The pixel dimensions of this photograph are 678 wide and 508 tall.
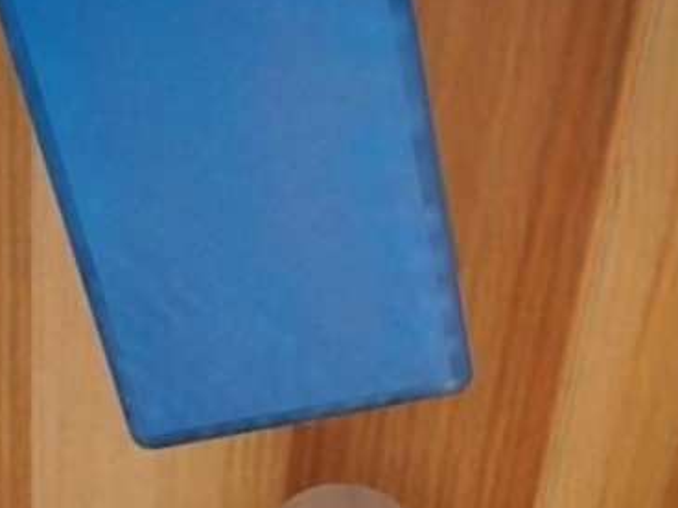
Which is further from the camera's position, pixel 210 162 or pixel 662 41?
pixel 662 41

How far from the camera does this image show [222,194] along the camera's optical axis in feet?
0.208

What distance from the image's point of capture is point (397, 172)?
0.063m

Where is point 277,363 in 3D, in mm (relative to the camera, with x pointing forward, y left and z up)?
(67, 5, -9)

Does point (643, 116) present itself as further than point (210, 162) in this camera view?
Yes

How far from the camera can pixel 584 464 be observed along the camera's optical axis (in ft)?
0.663

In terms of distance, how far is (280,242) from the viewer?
6.5 centimetres

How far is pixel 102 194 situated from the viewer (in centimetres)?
6.3

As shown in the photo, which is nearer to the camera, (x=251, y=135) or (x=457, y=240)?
(x=251, y=135)

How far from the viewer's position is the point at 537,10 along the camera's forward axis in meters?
0.173

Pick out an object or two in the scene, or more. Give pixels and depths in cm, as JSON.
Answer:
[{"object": "blue block", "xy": [242, 89], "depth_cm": 6.1}]

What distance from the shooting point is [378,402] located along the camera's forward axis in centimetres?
6.9

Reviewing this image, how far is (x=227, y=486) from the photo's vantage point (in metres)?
0.203

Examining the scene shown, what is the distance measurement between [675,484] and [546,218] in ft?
0.245

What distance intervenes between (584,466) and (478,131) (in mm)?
84

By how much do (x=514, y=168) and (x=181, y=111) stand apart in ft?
0.424

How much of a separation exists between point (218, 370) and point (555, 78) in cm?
12.9

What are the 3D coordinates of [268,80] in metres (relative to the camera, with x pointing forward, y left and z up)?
(0.061, 0.005, 0.012)
